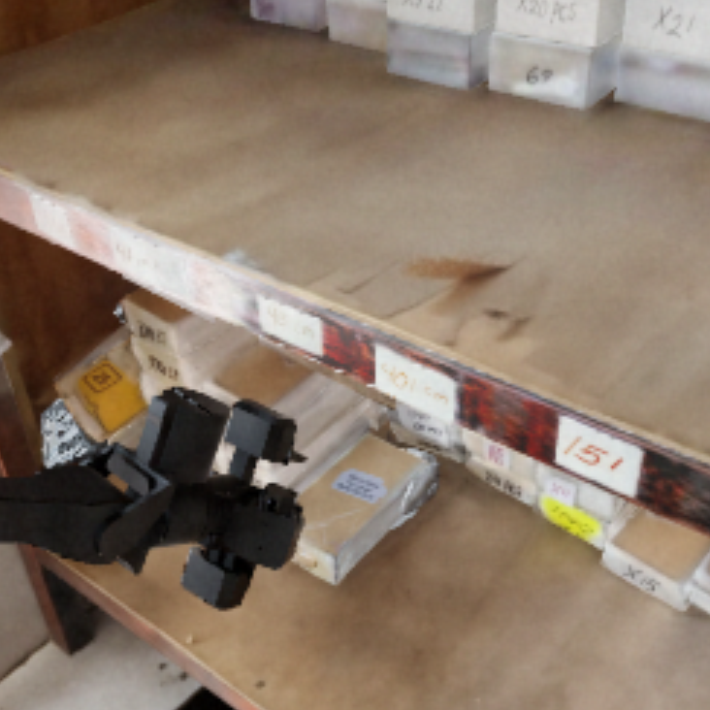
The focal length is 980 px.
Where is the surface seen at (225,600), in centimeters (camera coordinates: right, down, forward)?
(-11.7, 22.2, 86.8)

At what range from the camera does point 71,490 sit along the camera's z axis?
2.326ft

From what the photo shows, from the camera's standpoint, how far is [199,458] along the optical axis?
76.7cm

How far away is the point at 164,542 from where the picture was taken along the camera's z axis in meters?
0.775

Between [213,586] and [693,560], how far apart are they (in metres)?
0.478

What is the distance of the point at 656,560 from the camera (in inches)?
38.53

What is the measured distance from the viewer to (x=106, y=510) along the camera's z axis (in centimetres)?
71.1

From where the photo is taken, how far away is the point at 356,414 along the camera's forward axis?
115.5cm

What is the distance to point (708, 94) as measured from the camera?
74.6 cm

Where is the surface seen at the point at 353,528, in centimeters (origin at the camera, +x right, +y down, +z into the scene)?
(-0.2, 18.3, 102.4)

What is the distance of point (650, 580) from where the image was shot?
0.979 m

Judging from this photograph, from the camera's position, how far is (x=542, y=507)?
1.074m

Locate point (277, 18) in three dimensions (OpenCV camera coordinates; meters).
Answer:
(-0.077, -0.331, 1.007)

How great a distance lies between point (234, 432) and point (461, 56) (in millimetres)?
367
